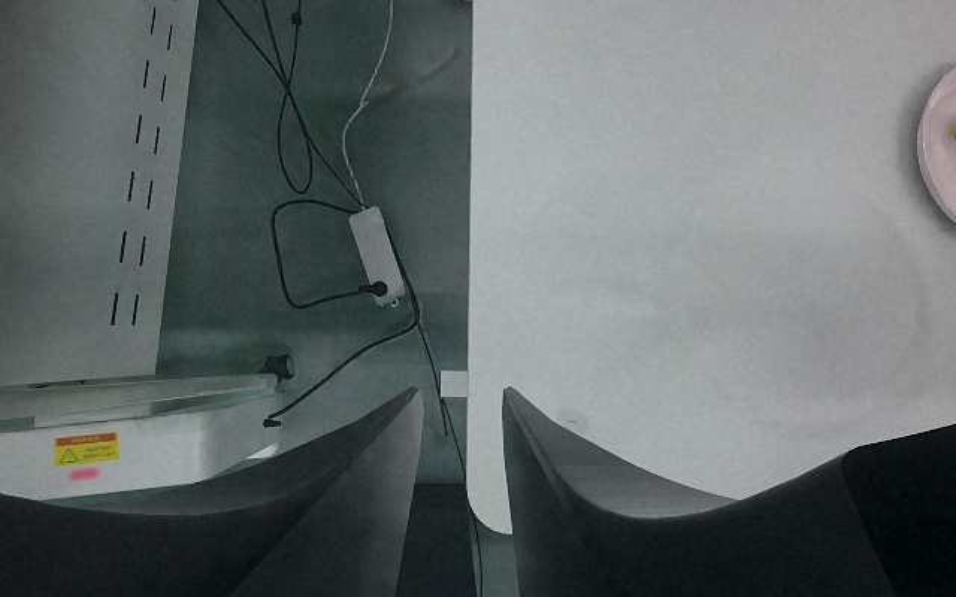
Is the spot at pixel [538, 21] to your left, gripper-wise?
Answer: No
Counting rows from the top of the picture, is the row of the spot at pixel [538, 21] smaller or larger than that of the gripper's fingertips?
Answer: Smaller
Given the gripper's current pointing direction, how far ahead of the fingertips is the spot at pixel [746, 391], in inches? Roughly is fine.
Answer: 6 in
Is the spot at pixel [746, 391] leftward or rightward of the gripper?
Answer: Right
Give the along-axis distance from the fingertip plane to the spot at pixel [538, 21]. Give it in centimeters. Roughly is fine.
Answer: 38 cm
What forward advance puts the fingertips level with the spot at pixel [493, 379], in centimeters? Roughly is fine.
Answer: 14 cm
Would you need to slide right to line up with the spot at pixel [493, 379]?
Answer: Yes
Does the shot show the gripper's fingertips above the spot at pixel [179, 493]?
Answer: Yes
